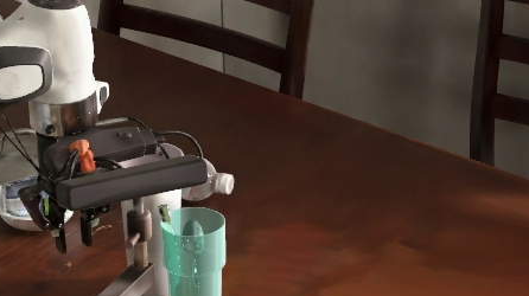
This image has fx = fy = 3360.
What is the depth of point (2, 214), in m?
4.71
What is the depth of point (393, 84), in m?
5.76
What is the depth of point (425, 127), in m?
5.74
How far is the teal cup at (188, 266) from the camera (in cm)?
442.4
